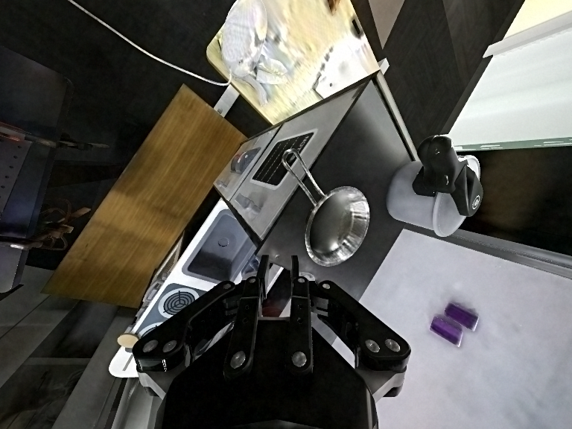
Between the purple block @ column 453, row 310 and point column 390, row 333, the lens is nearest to point column 390, row 333.
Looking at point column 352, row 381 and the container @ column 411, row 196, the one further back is the container @ column 411, row 196.
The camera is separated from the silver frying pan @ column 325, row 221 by 27 cm.
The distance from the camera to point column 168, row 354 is 8 cm.
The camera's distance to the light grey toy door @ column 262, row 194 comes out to 32 cm.
